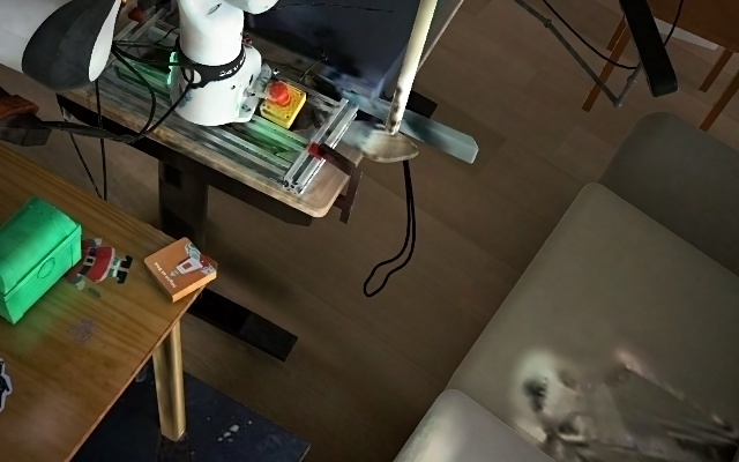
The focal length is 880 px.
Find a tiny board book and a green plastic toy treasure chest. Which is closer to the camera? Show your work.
Tiny board book: at (189, 265), depth ≈ 120.2 cm
Green plastic toy treasure chest: at (24, 256), depth ≈ 107.2 cm
Comparison: 107.2 < 120.2
Answer: green plastic toy treasure chest
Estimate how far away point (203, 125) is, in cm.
166.7
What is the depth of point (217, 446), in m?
1.631
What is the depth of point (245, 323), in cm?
214.8
